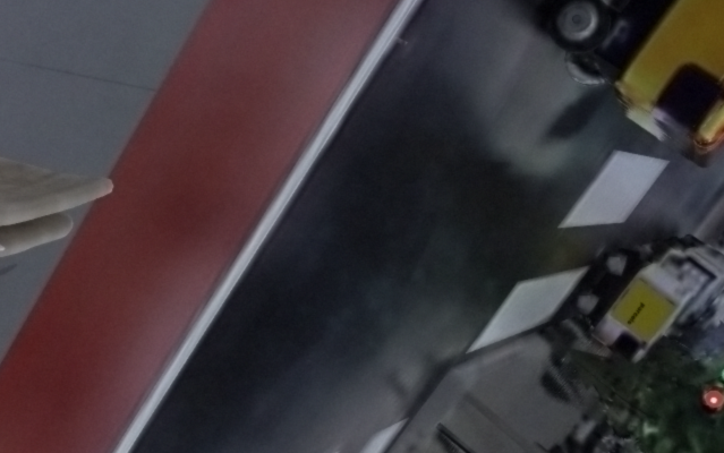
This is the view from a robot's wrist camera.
**Range to the spot at x=33, y=212?**
The camera is 24 cm from the spot at x=33, y=212.

**Range to the spot at x=28, y=24?**
The camera is 185 cm from the spot at x=28, y=24.

**Range to the spot at x=83, y=9?**
The camera is 194 cm from the spot at x=83, y=9.

